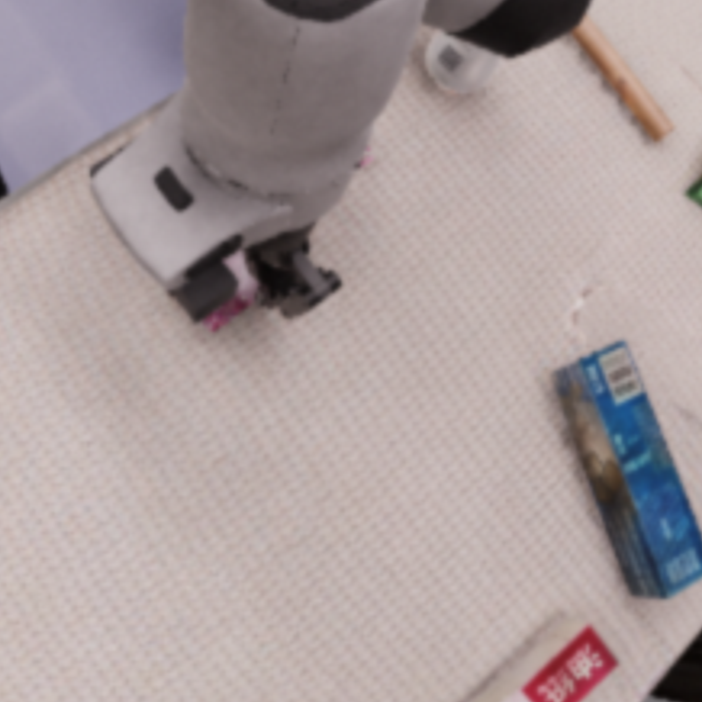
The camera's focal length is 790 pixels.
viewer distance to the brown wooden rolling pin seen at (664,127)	65.8 centimeters
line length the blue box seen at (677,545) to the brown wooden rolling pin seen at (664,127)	36.8 centimeters
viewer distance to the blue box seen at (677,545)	53.9 centimeters
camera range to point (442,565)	55.6 centimeters
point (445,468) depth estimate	57.2 centimeters
